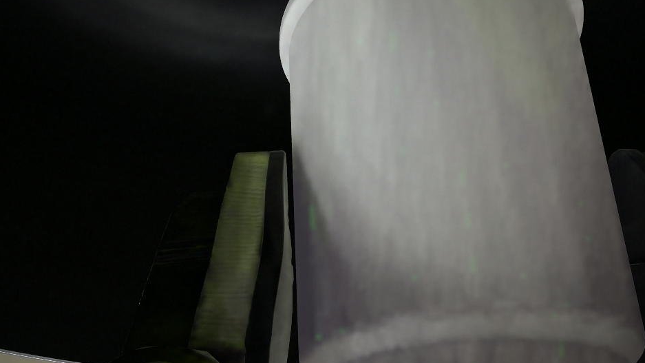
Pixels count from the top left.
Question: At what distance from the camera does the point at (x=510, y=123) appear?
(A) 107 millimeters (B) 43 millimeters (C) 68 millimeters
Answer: C

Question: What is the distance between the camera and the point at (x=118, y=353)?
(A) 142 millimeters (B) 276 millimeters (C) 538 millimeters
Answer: A

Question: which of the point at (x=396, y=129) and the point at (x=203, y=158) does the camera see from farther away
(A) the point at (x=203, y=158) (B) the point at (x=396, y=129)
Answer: A

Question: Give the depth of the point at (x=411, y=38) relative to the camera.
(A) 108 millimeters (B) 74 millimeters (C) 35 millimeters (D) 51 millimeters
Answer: B

